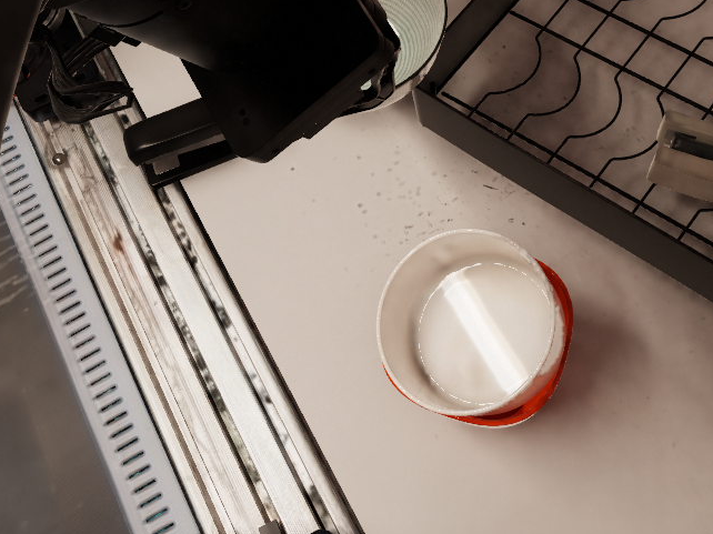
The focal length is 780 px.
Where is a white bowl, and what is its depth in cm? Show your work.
Location: (459, 351)
Edge pixels: (376, 322), (565, 322)
Span in pixels = 565 - 376 = 189 px
Real span ≈ 11.0 cm
Distance = focal length · real span / span in pixels = 780 · 11.0 / 189 = 45.4 cm
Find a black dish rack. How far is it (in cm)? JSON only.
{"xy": [459, 49], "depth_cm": 58.4}
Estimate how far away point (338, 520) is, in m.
0.51
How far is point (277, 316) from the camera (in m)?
0.57
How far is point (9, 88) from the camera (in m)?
0.12
